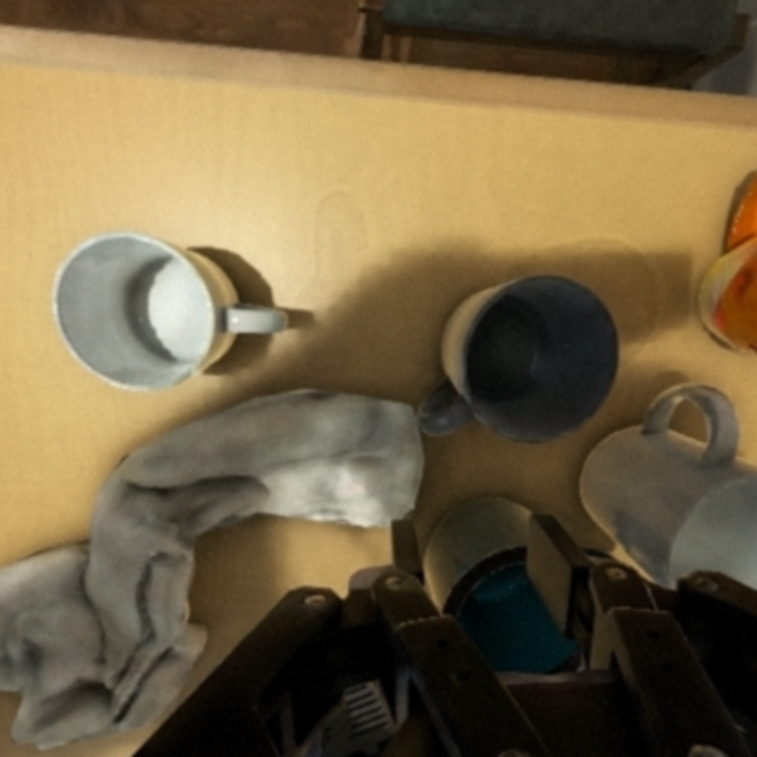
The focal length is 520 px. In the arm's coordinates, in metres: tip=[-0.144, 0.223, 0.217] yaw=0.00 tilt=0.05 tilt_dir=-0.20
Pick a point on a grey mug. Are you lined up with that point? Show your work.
Grey mug: at (567, 345)
Spot straight below the gripper: (410, 424)
Gap right in the picture ~ 0.101 m
Gap up in the picture ~ 0.046 m
Picture right, in the arm's axes = (cos(yaw), sin(yaw)) = (cos(0.00), sin(0.00)) = (1.000, 0.000)
Picture up, in the arm's axes = (-sin(yaw), cos(yaw)) = (0.000, 1.000)
Move = gap right * picture right + gap up * picture up = 0.101 * (1.000, 0.000) + 0.046 * (0.000, 1.000) = (0.101, 0.046) m
Target = tip + move = (-0.144, 0.223) + (0.101, 0.046) = (-0.043, 0.269) m
Length of the move = sqrt(0.101**2 + 0.046**2) = 0.111 m
Lined up (within 0.02 m)? 0.111 >= 0.02, so no
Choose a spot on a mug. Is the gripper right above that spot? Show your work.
Mug: at (170, 298)
Spot straight below the gripper: (410, 424)
Gap right in the picture ~ -0.149 m
Gap up in the picture ~ 0.077 m
Picture right, in the arm's axes = (cos(yaw), sin(yaw)) = (cos(0.00), sin(0.00)) = (1.000, 0.000)
Picture up, in the arm's axes = (-sin(yaw), cos(yaw)) = (0.000, 1.000)
Move = gap right * picture right + gap up * picture up = -0.149 * (1.000, 0.000) + 0.077 * (0.000, 1.000) = (-0.149, 0.077) m
Target = tip + move = (-0.144, 0.223) + (-0.149, 0.077) = (-0.293, 0.300) m
Length of the move = sqrt((-0.149)**2 + 0.077**2) = 0.168 m
Lined up (within 0.02 m)? 0.168 >= 0.02, so no
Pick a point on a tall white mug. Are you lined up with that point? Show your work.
Tall white mug: at (658, 516)
Spot straight below the gripper: (410, 424)
Gap right in the picture ~ 0.130 m
Gap up in the picture ~ -0.041 m
Picture right, in the arm's axes = (cos(yaw), sin(yaw)) = (cos(0.00), sin(0.00)) = (1.000, 0.000)
Picture up, in the arm's axes = (-sin(yaw), cos(yaw)) = (0.000, 1.000)
Move = gap right * picture right + gap up * picture up = 0.130 * (1.000, 0.000) + (-0.041) * (0.000, 1.000) = (0.130, -0.041) m
Target = tip + move = (-0.144, 0.223) + (0.130, -0.041) = (-0.014, 0.182) m
Length of the move = sqrt(0.130**2 + (-0.041)**2) = 0.136 m
Lined up (within 0.02 m)? 0.136 >= 0.02, so no
